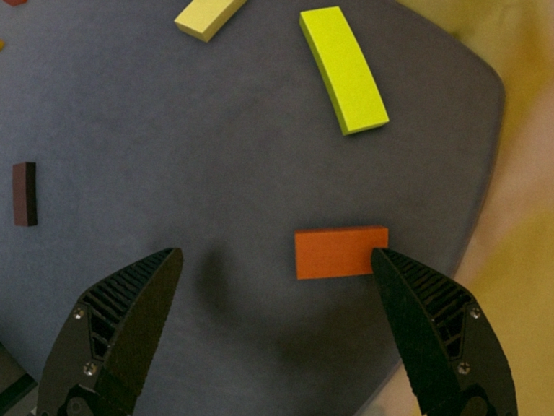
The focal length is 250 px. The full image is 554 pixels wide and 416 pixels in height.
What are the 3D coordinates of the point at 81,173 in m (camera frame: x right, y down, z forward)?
(-0.156, -0.027, 0.158)

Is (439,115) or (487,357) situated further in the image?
(439,115)

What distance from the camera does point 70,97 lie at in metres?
0.152

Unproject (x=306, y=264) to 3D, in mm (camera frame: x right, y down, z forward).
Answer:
(17, 34, 146)

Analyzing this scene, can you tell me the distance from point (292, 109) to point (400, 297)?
0.408 ft

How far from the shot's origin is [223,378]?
17.1 cm

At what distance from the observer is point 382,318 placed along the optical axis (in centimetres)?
16.4

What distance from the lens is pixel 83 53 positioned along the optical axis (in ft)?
0.488

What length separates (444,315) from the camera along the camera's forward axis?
0.231ft

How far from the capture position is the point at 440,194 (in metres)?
0.155

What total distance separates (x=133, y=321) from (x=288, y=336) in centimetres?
12.4

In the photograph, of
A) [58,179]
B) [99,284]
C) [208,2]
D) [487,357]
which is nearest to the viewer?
[487,357]

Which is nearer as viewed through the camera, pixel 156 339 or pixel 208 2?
pixel 156 339

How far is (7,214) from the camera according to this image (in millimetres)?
163

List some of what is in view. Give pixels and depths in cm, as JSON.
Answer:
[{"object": "long yellow block", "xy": [335, 48], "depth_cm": 13.5}, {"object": "dark brown block", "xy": [27, 191], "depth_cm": 14.9}, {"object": "orange block", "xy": [346, 258], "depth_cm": 14.6}]

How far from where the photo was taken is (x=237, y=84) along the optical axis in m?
0.151

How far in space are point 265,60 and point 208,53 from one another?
4.1cm
